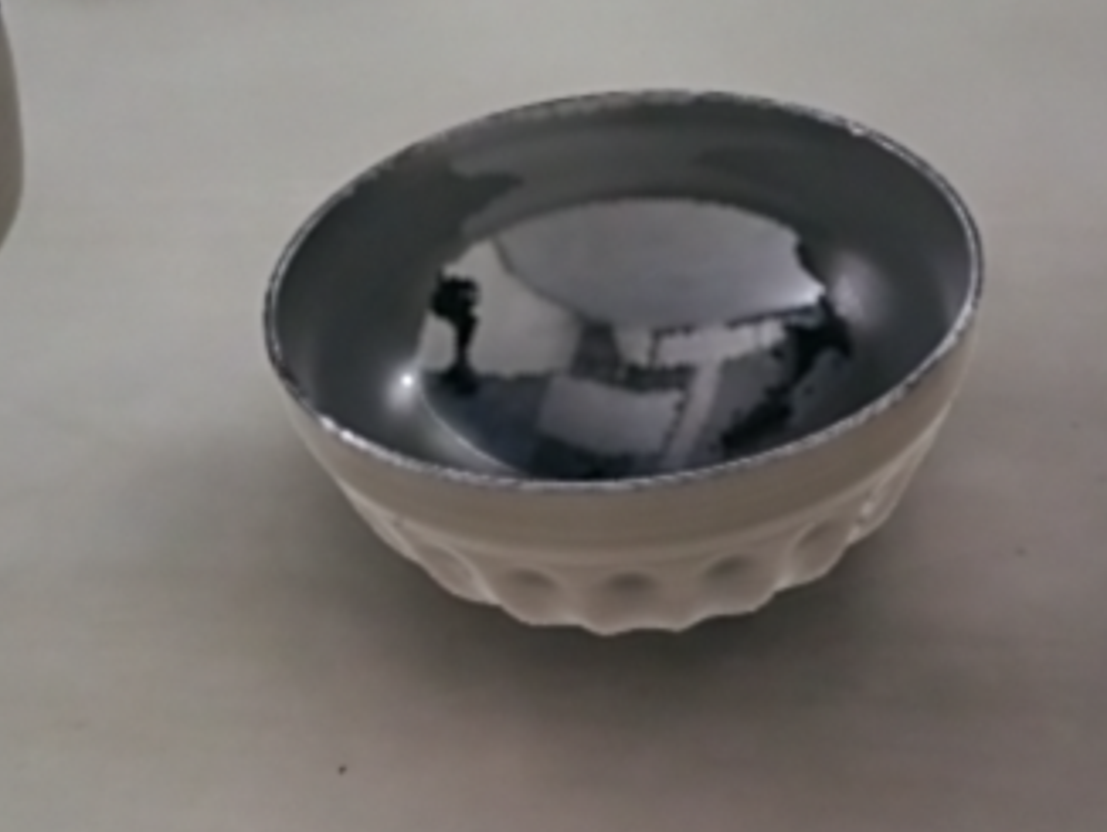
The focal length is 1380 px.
I need the width of the steel bowl at (694,388). Report lengths in millimetres.
121 mm
What depth would a depth sensor at the camera report for the steel bowl at (694,388) (millimetres)?
319 mm
